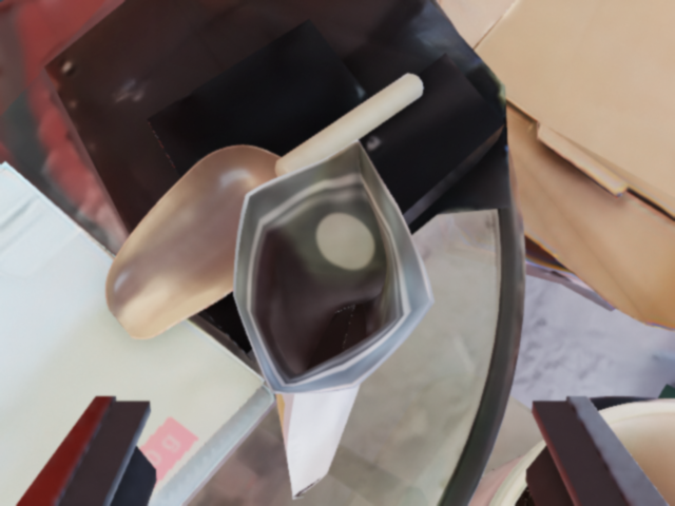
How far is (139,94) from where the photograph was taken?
0.460 m

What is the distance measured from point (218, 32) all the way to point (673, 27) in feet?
1.287

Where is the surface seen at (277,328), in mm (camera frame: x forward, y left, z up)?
(313, 24, -30)

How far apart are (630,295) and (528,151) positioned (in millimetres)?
141

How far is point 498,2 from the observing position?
25.67 inches

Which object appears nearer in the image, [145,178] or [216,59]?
[145,178]

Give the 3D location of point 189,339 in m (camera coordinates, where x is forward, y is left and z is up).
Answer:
(0.379, 0.073, -0.043)

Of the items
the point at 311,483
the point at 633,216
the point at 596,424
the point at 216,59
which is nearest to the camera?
the point at 596,424

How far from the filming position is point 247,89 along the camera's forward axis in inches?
16.60

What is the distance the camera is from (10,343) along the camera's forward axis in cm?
38.1

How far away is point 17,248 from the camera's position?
39.9 cm

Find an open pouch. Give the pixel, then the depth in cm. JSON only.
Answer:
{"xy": [300, 260], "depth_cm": 27.9}

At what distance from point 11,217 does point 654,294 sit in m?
0.457

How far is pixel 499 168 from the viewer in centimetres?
44.5

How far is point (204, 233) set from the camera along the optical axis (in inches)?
15.35

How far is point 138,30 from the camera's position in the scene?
18.79 inches

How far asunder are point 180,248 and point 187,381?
66 millimetres

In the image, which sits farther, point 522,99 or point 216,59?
point 522,99
